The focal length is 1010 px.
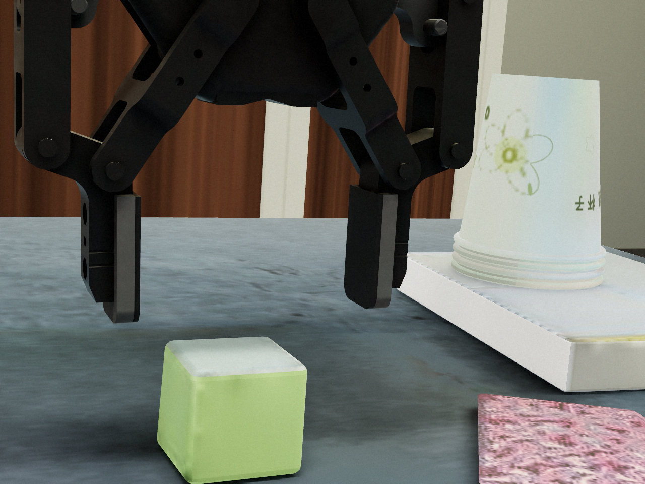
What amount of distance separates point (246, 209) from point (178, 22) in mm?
1006

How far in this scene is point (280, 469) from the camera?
305mm

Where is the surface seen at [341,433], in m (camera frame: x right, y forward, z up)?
(0.007, 0.347, -0.066)

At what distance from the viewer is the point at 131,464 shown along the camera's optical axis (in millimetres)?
310

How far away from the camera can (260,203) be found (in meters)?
1.284

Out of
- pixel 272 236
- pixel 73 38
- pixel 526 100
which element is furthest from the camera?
pixel 73 38

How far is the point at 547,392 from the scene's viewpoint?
1.340ft

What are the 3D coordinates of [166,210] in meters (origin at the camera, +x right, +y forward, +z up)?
(-0.189, 1.220, 0.037)

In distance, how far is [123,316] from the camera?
0.287 meters

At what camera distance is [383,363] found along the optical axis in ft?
1.420

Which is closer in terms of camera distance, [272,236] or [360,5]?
[360,5]

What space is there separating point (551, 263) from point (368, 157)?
0.202 metres

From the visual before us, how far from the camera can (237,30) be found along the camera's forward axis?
27.5 cm

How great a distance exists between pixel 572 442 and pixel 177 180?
93.1cm

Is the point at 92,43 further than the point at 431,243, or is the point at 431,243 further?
the point at 92,43

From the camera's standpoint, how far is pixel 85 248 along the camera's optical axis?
289 mm

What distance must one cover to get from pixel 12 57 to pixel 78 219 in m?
0.425
